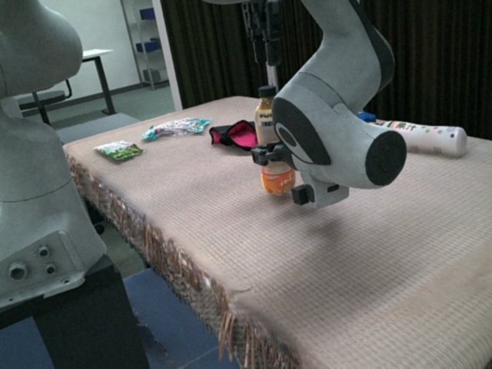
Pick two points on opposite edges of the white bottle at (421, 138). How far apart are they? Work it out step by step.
True span ≈ 5.7 cm
Edges: (420, 151), (423, 125)
Span in the image = sqrt((423 - 420)^2 + (151 - 125)^2) = 26 px
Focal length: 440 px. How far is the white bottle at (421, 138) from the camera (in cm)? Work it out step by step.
Depth = focal length * true span / span in the image = 440 * 5.7 / 26 = 96.5 cm
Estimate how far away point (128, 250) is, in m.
2.214
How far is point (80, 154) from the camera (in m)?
1.386
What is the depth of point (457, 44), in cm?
131.2
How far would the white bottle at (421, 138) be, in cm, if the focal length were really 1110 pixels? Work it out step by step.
Depth = focal length * true span / span in the image = 1110 * 5.7 / 26 = 243.3 cm
